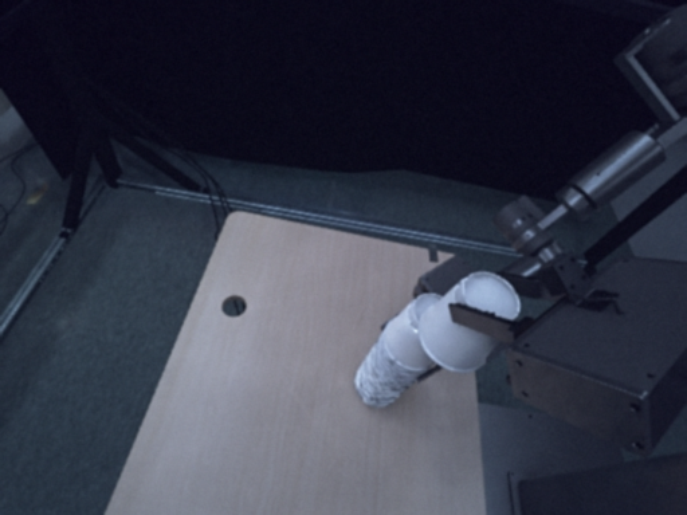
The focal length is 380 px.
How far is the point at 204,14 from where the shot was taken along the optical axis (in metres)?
1.37

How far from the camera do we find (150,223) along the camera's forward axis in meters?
1.76

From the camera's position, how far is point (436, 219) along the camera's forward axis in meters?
2.08

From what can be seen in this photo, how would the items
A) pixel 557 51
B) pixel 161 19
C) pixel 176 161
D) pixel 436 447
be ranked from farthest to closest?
pixel 176 161, pixel 557 51, pixel 161 19, pixel 436 447

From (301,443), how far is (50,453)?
41.48 inches

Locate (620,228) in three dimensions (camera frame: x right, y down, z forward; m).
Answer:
(1.335, -0.139, 1.831)

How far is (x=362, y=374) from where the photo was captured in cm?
66.9

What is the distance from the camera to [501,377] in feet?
5.25

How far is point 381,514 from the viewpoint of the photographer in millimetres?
612

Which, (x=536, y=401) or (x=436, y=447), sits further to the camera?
(x=436, y=447)

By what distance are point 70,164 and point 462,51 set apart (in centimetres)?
179.4

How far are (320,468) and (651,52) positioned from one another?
80.7 centimetres

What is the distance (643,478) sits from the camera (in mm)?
634

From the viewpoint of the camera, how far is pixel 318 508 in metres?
0.60

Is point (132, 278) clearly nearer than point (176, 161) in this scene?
Yes

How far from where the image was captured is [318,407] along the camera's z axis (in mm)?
690

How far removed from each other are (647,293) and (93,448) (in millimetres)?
1516

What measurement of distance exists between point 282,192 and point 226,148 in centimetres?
34.9

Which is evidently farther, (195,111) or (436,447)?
(195,111)

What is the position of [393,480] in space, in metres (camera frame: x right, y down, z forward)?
(0.085, 0.377, 0.642)

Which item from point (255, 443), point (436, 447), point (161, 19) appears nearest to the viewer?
point (255, 443)

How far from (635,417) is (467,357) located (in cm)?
19.8

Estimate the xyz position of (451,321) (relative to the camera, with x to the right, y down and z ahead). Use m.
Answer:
(0.110, 0.065, 0.385)
